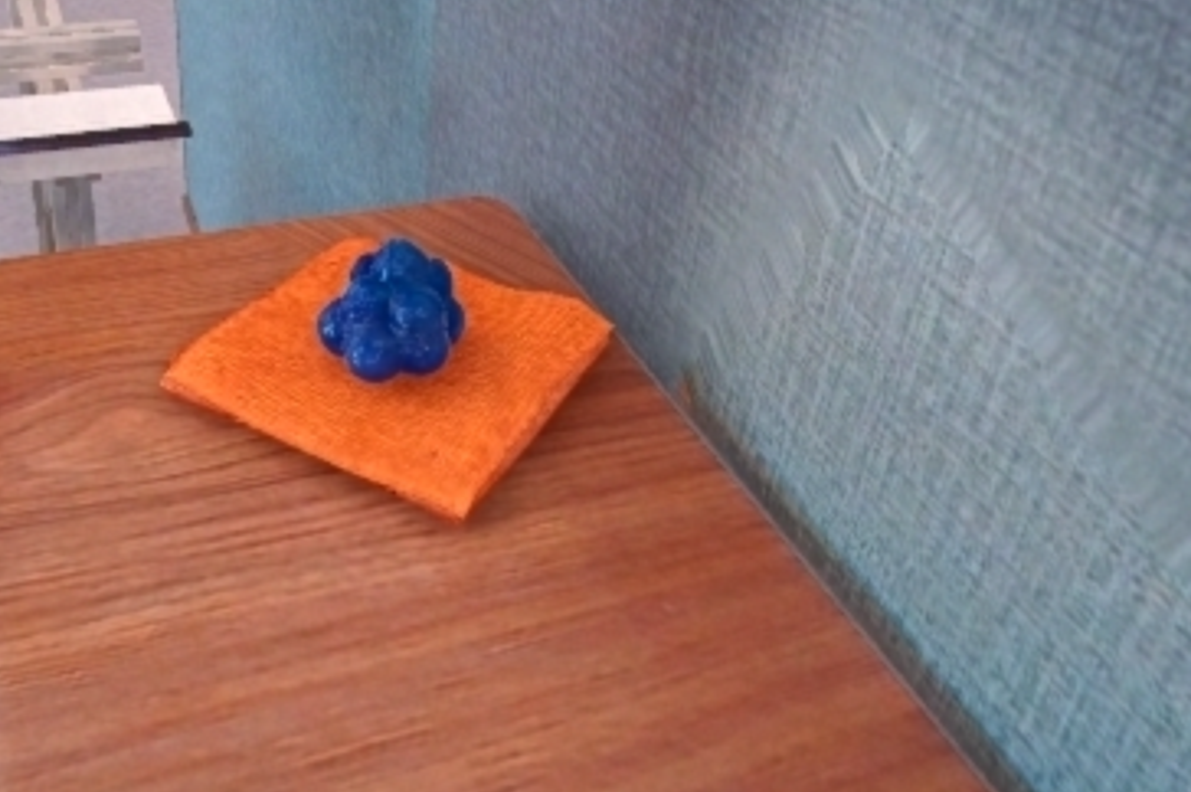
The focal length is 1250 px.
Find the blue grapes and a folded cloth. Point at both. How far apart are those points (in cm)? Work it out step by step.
Blue grapes: pixel (387, 315), depth ~ 37.8 cm
Folded cloth: pixel (404, 430), depth ~ 36.6 cm
Offset in the image plane ~ 3.3 cm
Depth offset = 37.8 - 36.6 = 1.2 cm
Straight-line distance = sqrt(offset in the image plane**2 + depth offset**2) = sqrt(3.3**2 + 1.2**2) = 3.5 cm
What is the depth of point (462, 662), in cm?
30.4
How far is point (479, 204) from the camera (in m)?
0.500
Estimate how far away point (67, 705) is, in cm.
28.6
